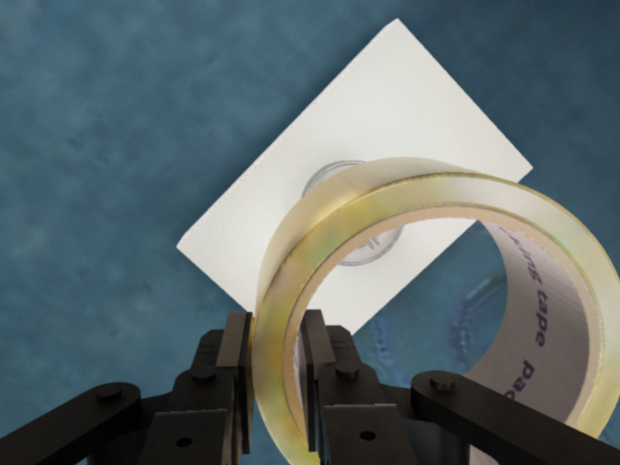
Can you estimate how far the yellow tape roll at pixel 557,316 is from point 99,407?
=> ~12.6 centimetres
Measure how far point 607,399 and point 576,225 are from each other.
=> ~4.9 centimetres
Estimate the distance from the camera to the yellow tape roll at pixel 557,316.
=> ~16.1 centimetres
